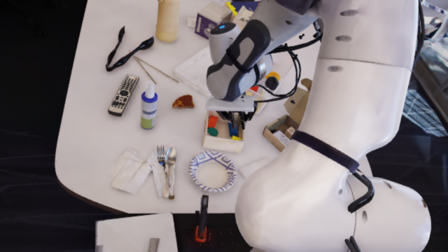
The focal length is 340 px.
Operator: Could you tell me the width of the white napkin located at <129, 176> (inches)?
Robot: Probably around 4.8 inches.
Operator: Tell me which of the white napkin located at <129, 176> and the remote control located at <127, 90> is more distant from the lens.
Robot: The remote control is deeper.
